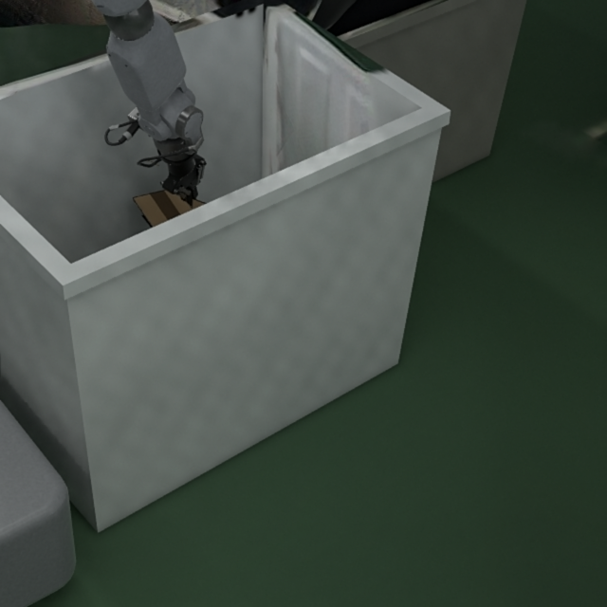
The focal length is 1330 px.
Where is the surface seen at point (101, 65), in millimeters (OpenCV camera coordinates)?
(-361, -426, 2382)

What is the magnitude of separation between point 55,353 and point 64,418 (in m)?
0.164

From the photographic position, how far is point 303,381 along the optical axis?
252.1 cm

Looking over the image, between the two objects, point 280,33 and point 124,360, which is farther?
point 280,33

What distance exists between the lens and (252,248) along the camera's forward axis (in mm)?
2177

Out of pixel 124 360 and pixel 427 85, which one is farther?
pixel 427 85

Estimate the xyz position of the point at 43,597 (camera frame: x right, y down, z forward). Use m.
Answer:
(-0.429, 0.483, 2.191)

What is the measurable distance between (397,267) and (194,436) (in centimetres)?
49.6

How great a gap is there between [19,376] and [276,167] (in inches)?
29.30

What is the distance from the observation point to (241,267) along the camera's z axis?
2.189 m

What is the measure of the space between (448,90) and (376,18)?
31.8 centimetres

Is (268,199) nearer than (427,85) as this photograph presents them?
Yes

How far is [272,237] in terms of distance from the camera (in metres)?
2.196

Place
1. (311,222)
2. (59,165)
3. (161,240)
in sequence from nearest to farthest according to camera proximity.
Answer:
(161,240)
(311,222)
(59,165)

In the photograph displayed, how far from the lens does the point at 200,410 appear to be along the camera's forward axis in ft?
7.720

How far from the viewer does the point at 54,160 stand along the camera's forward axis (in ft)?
7.974

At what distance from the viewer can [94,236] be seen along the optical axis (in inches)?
102.42

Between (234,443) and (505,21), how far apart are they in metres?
1.182

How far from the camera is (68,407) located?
2180 mm

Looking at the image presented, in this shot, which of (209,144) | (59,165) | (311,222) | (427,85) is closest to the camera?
(311,222)

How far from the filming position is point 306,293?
2357 mm

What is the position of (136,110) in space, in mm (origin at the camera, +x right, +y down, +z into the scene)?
(-295, -340, 2346)

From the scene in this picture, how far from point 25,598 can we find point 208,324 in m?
0.535
